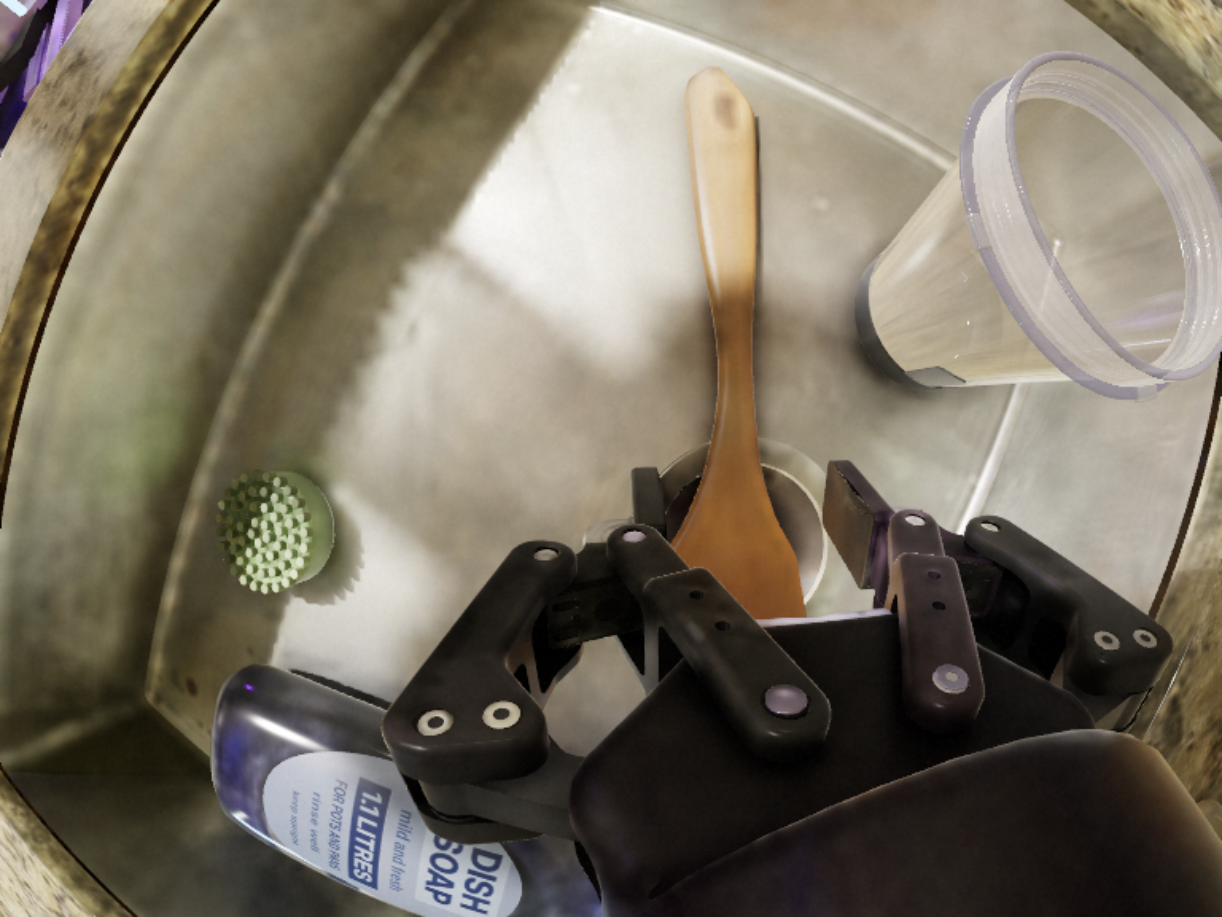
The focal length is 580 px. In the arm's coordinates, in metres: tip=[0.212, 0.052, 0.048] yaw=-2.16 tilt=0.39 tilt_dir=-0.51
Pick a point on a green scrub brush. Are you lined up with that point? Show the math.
Green scrub brush: pixel (272, 507)
Where the gripper would land: (710, 479)
Error right in the image ≈ -0.209 m
Error up in the image ≈ -0.009 m
Image right, in the arm's axes = (cos(yaw), sin(yaw)) = (cos(-2.16), sin(-2.16)) = (-0.556, -0.831)
Image up, in the arm's axes = (-sin(yaw), cos(yaw)) = (0.831, -0.556)
Move = error right * image right + error up * image up = -0.209 * (-0.556, -0.831) + (-0.009) * (0.831, -0.556) = (0.109, 0.179) m
Goal = tip + move = (0.212, 0.052) + (0.109, 0.179) = (0.321, 0.231) m
Length of the move = sqrt(0.109^2 + 0.179^2) = 0.210 m
Lined up (within 0.02 m)? 0.210 >= 0.02, so no
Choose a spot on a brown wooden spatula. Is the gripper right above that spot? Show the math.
Brown wooden spatula: pixel (729, 513)
Where the gripper would land: (710, 479)
Error right in the image ≈ 0.008 m
Error up in the image ≈ -0.015 m
Image right, in the arm's axes = (cos(yaw), sin(yaw)) = (cos(-2.16), sin(-2.16)) = (-0.556, -0.831)
Image up, in the arm's axes = (-sin(yaw), cos(yaw)) = (0.831, -0.556)
Move = error right * image right + error up * image up = 0.008 * (-0.556, -0.831) + (-0.015) * (0.831, -0.556) = (-0.017, 0.002) m
Goal = tip + move = (0.212, 0.052) + (-0.017, 0.002) = (0.195, 0.054) m
Length of the move = sqrt((-0.017)^2 + 0.002^2) = 0.017 m
Lined up (within 0.02 m)? 0.017 < 0.02, so yes
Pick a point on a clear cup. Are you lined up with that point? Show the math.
Clear cup: pixel (1081, 185)
Where the gripper would land: (710, 479)
Error right in the image ≈ 0.139 m
Error up in the image ≈ 0.106 m
Image right, in the arm's axes = (cos(yaw), sin(yaw)) = (cos(-2.16), sin(-2.16)) = (-0.556, -0.831)
Image up, in the arm's axes = (-sin(yaw), cos(yaw)) = (0.831, -0.556)
Move = error right * image right + error up * image up = 0.139 * (-0.556, -0.831) + 0.106 * (0.831, -0.556) = (0.011, -0.174) m
Goal = tip + move = (0.212, 0.052) + (0.011, -0.174) = (0.223, -0.122) m
Length of the move = sqrt(0.011^2 + (-0.174)^2) = 0.174 m
Lined up (within 0.02 m)? 0.174 >= 0.02, so no
